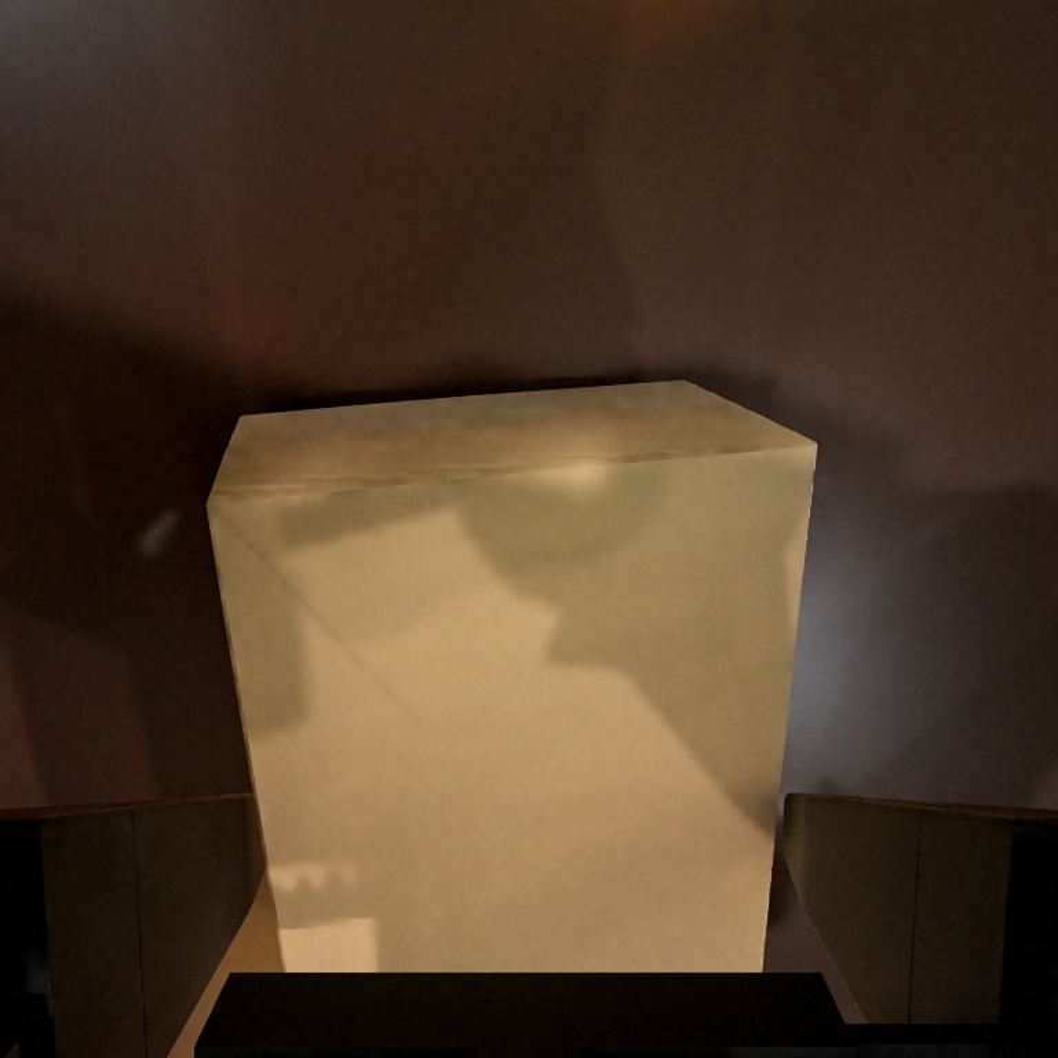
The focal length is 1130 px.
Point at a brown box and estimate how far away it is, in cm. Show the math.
Location: (609, 732)
Edge pixels: (234, 676), (792, 676)
Apparent size = 792 - 234 = 558 px
True size ≈ 8.3 cm
Depth = focal length × true size / apparent size = 1130 × 8.3 / 558 = 16.8 cm
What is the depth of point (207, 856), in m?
0.159
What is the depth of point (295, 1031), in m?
0.084
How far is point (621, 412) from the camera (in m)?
0.172
